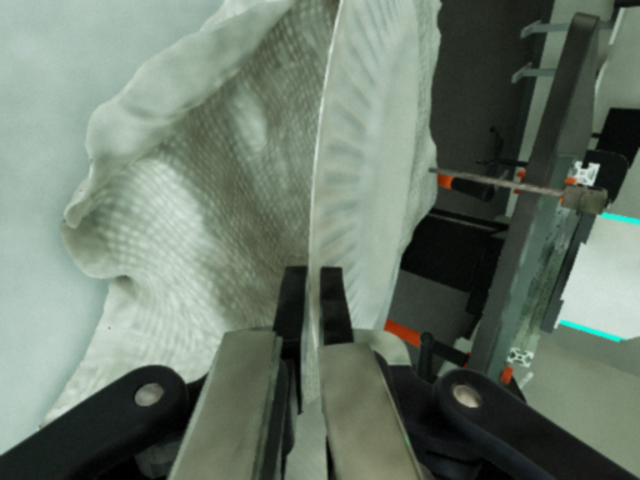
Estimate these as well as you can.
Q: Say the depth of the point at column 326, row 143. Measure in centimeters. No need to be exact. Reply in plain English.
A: The point at column 326, row 143 has a depth from the camera of 10 cm.
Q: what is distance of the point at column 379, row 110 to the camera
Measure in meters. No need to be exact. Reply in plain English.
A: The camera is separated from the point at column 379, row 110 by 0.12 m.
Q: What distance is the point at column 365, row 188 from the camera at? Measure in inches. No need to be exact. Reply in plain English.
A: Looking through the camera, the point at column 365, row 188 is about 5 in away.
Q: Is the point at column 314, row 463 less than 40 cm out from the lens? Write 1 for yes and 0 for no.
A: 1
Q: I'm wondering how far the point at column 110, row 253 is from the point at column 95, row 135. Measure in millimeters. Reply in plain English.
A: Going straight from the point at column 95, row 135 to the point at column 110, row 253 covers 62 mm.
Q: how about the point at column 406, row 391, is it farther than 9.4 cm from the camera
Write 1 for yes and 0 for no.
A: 0
